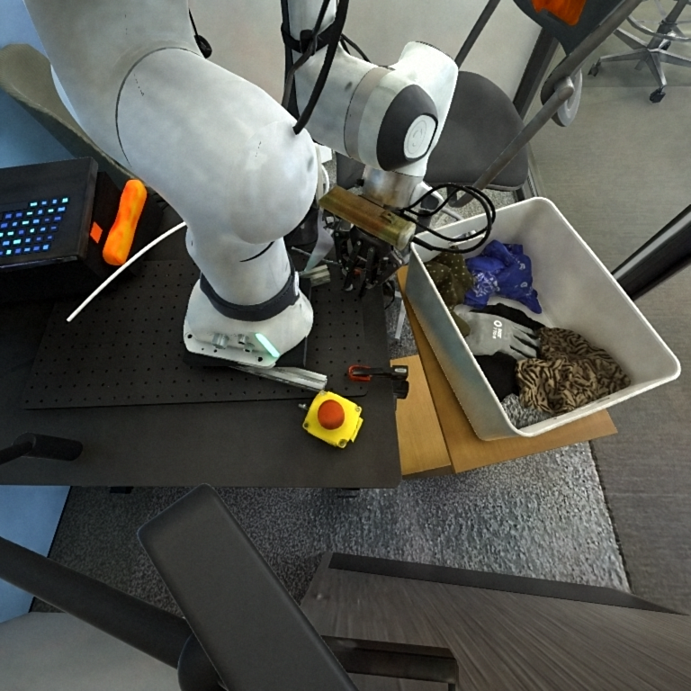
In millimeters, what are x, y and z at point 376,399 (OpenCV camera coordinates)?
(55, 96, 579)

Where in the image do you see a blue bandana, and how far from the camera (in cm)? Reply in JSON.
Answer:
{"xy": [502, 273], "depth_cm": 69.0}

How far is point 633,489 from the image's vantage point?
3.866 feet

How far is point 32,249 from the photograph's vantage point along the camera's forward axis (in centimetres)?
56.1

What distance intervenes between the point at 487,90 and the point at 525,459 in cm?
121.6

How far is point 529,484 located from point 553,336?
80.3 cm

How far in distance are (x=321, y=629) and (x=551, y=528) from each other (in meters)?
1.01

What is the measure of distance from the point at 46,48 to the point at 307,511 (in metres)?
1.24

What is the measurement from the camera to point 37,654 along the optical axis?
79.5cm

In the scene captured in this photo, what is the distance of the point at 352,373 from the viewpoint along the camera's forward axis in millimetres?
586

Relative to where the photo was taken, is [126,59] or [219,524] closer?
[219,524]

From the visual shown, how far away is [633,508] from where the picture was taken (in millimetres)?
1154

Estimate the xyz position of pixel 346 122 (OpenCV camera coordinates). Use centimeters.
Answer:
(0.2, -25.0, 37.1)

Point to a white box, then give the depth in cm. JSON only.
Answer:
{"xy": [565, 262], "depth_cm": 63.5}

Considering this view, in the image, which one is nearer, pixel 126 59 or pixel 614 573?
pixel 126 59

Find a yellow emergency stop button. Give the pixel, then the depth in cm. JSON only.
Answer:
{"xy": [343, 417], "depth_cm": 46.5}

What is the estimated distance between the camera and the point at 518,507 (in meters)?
1.16

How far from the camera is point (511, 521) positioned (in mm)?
1145

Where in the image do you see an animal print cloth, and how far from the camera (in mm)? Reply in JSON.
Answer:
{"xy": [564, 371], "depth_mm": 588}

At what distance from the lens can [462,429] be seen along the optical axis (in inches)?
24.79

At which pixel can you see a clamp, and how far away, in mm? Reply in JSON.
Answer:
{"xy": [399, 390], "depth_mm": 625}

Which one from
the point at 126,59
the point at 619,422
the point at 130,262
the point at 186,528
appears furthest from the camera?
the point at 619,422
